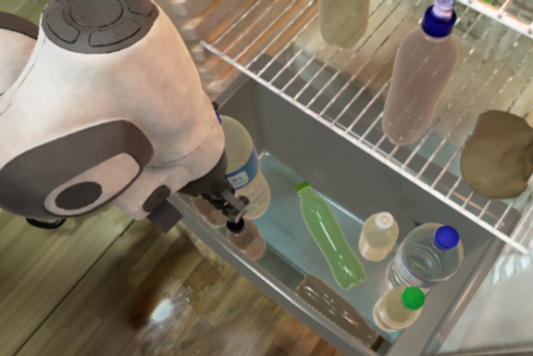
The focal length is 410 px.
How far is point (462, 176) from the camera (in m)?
0.494
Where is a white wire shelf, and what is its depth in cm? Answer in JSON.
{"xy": [521, 249], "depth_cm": 47.4}
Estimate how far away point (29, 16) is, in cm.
122.8
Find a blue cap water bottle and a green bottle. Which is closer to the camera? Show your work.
Blue cap water bottle: at (413, 260), depth ~ 57.0 cm
Green bottle: at (348, 273), depth ~ 75.5 cm
Depths: 57.0 < 75.5
Closer: blue cap water bottle
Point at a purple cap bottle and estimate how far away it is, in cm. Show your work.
Position in the image: (419, 76)
Edges: (391, 80), (443, 92)
Apparent size = sqrt((443 - 391)**2 + (92 - 80)**2) = 53 px
Physical size ~ 5.4 cm
Depth = focal length * physical size / apparent size = 410 * 5.4 / 53 = 41.8 cm
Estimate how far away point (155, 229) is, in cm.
96.9
